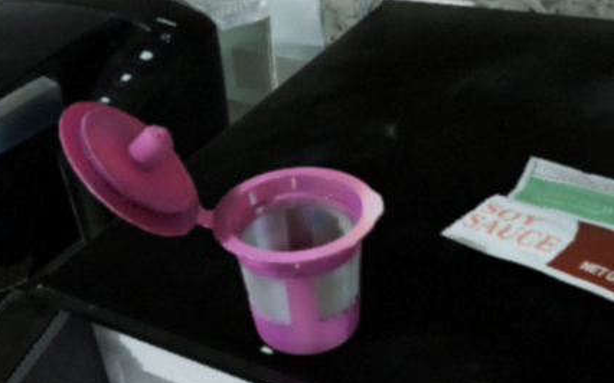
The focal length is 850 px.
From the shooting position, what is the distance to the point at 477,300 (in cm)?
28.8

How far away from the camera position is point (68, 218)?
503mm

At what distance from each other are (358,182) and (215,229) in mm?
49

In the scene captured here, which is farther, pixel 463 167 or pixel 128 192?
pixel 463 167

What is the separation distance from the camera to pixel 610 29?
463 mm

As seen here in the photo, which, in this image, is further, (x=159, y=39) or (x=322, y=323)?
(x=159, y=39)

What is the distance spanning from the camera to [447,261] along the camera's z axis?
1.004ft

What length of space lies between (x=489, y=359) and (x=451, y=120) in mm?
155

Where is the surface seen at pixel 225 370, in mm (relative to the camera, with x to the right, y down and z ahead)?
(-26, 58, 273)

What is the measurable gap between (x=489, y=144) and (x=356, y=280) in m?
0.13

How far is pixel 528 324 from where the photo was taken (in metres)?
0.28

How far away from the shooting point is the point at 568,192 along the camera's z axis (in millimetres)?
332

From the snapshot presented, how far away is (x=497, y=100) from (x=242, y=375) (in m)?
0.20

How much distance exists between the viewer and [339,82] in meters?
0.44

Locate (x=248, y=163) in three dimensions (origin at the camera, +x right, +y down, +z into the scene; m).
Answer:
(-0.026, -0.012, 0.377)

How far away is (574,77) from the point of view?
1.376 feet

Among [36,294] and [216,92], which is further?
[216,92]
